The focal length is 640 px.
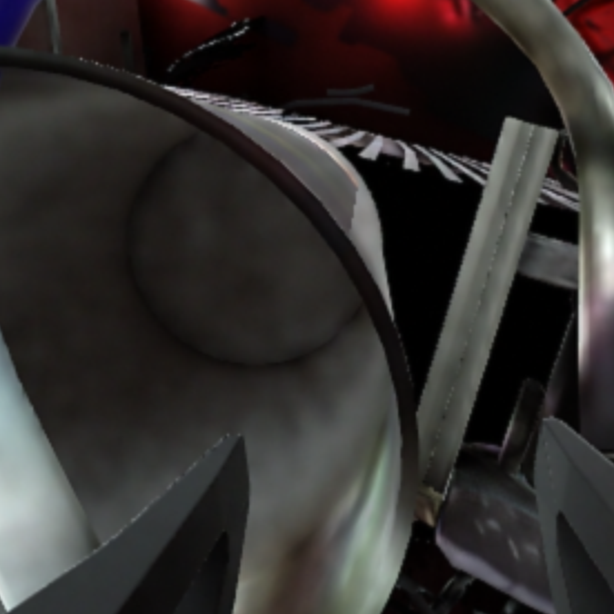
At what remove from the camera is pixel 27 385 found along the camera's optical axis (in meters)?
0.23

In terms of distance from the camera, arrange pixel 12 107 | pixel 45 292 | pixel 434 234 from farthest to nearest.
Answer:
1. pixel 434 234
2. pixel 45 292
3. pixel 12 107

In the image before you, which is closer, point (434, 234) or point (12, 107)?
point (12, 107)

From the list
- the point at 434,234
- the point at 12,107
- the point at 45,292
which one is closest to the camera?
the point at 12,107

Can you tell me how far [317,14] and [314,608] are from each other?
2.368ft

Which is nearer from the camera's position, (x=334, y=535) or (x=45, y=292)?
(x=334, y=535)

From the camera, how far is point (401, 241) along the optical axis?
11.69 inches

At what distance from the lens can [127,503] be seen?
21.9 cm

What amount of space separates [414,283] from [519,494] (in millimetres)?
104

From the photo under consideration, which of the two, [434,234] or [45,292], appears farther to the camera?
[434,234]

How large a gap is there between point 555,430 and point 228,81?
74.9 centimetres

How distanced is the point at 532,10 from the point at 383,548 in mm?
124

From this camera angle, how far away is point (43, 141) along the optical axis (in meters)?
0.19

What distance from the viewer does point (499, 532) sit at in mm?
280

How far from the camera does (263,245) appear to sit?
0.30 m

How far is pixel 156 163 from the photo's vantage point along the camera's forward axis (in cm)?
29.8

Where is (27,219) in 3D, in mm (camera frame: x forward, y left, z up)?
(226, 90, 30)

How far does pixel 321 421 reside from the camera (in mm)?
235

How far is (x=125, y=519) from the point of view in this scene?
0.699 feet

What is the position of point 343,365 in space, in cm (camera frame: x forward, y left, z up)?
(26.4, -1.6, -2.3)

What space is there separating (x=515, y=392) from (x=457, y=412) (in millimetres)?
41

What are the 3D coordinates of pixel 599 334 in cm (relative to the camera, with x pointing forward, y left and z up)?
(11.7, -5.6, -0.5)

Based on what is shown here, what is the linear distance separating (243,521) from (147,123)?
0.515 ft
